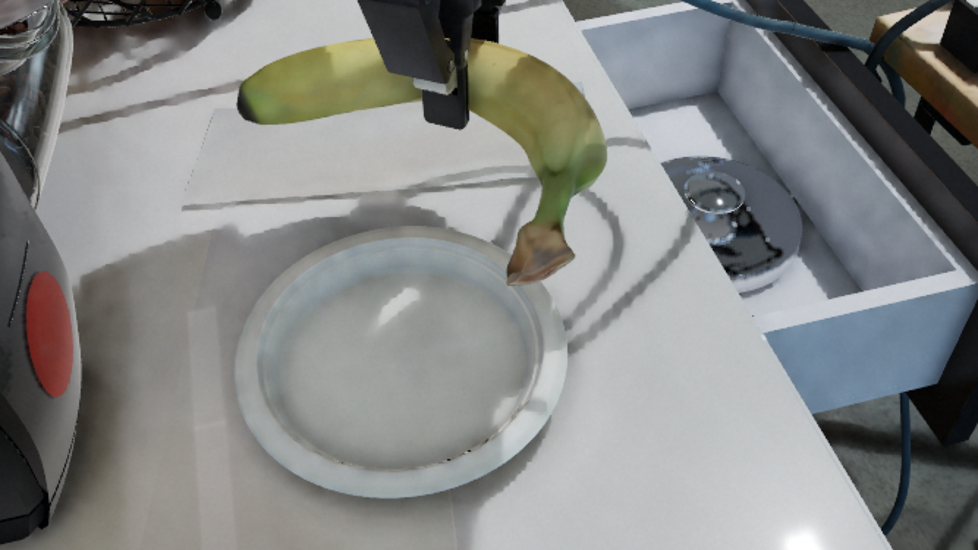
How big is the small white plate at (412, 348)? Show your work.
Actual span ≈ 14.9 cm
Edges: (234, 362), (567, 362)
Span in pixels = 567 − 234 = 333 px
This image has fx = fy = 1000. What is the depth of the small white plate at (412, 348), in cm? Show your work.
Depth = focal length × actual span ÷ span in pixels = 1000 × 14.9 ÷ 333 = 44.7 cm
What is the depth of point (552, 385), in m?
0.433
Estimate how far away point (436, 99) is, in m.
0.461
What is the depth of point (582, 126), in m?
0.424
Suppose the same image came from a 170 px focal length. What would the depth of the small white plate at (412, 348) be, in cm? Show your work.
Depth = focal length × actual span ÷ span in pixels = 170 × 14.9 ÷ 333 = 7.6 cm
